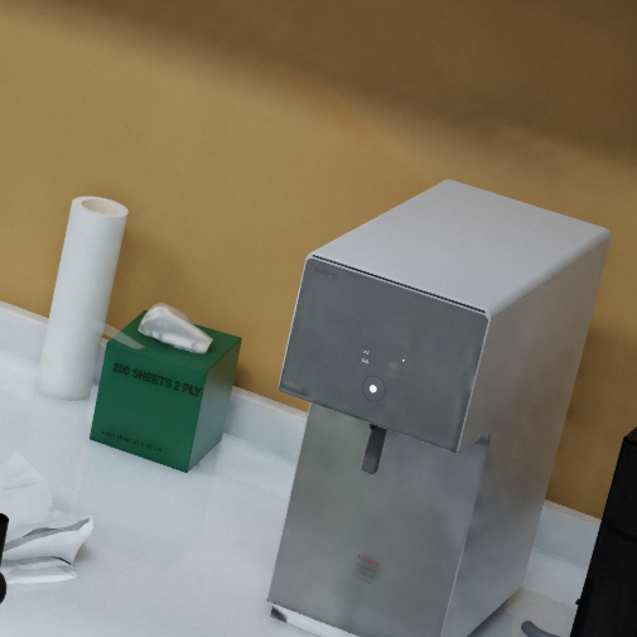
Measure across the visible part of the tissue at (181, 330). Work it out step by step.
True size ≈ 7.6 cm
Opposite edges: (145, 314), (210, 343)
Size in pixels = √((210 − 145)² + (343 − 314)²) = 71 px
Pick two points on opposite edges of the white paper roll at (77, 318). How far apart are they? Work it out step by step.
True size ≈ 22.1 cm
Opposite edges: (61, 399), (101, 198)
Size in pixels = √((101 − 61)² + (399 − 198)²) = 205 px
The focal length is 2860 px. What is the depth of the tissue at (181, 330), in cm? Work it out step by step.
Depth = focal length × true size / size in pixels = 2860 × 7.6 / 71 = 306.1 cm
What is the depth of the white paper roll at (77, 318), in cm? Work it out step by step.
Depth = focal length × true size / size in pixels = 2860 × 22.1 / 205 = 308.3 cm
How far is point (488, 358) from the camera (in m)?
2.425
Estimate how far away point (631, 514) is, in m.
2.386
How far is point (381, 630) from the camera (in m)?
2.616
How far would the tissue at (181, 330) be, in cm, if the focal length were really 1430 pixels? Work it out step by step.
Depth = focal length × true size / size in pixels = 1430 × 7.6 / 71 = 153.1 cm
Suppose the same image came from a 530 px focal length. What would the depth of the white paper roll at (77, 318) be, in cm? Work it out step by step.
Depth = focal length × true size / size in pixels = 530 × 22.1 / 205 = 57.1 cm
